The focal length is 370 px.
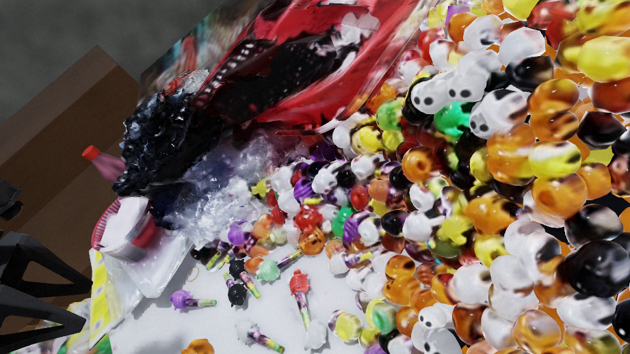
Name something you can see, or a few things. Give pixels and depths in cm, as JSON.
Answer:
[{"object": "white spiky bulb tube", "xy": [247, 331], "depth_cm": 49.8}, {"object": "black plastic bag", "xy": [150, 133], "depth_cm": 66.9}]

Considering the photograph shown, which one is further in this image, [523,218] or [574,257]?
[523,218]

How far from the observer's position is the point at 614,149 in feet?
1.028

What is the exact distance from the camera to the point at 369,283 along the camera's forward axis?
43.6cm

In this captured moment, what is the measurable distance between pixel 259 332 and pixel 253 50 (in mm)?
481

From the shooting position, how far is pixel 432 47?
0.424 metres

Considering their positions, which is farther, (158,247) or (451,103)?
(158,247)

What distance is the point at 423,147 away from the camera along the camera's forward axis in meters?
0.407

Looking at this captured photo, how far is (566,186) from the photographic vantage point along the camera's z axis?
0.291m

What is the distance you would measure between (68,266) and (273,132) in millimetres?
343

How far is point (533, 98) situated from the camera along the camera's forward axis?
314mm

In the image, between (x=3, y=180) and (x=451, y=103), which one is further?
(x=451, y=103)

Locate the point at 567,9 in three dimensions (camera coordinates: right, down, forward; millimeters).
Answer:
(235, -157, 337)

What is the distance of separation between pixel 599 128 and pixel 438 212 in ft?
0.522

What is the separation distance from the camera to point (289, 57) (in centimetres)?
60.2

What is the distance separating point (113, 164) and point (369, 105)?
56.8 centimetres

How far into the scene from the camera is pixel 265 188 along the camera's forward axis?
0.631 metres

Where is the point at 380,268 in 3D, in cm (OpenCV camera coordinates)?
(8.0, 11.1, 44.8)
